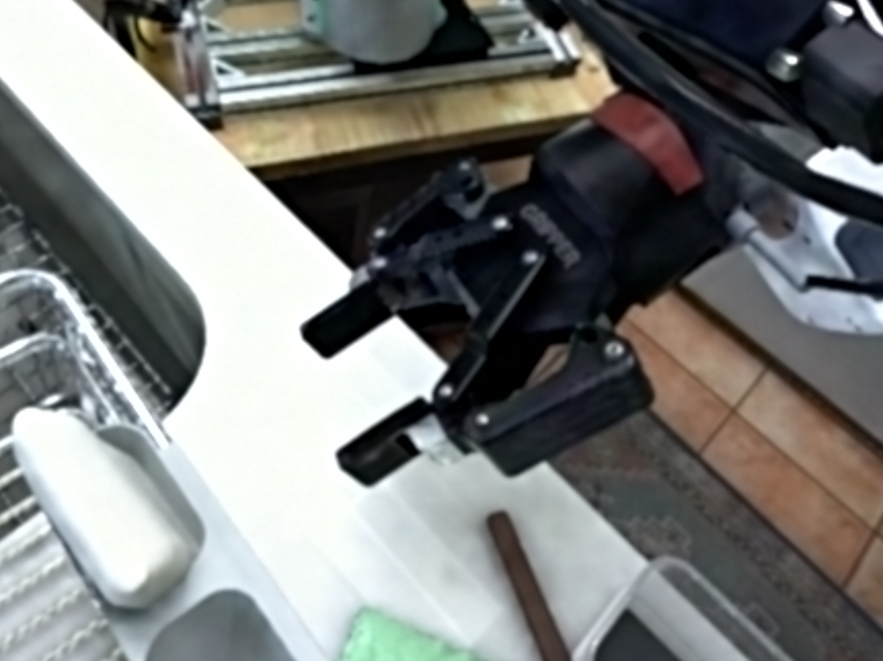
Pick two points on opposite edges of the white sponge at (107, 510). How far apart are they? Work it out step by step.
True size ≈ 8.2 cm
Opposite edges: (34, 408), (168, 594)
Size in the image = sqrt((168 - 34)^2 + (594 - 408)^2) = 229 px
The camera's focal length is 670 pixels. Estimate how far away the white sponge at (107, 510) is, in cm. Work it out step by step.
Depth = focal length * true size / size in the image = 670 * 8.2 / 229 = 24.0 cm
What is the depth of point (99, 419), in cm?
39.4
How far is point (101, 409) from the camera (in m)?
0.337
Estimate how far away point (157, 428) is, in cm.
29.2
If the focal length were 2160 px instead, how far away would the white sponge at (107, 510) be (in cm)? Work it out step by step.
Depth = focal length * true size / size in the image = 2160 * 8.2 / 229 = 77.3 cm
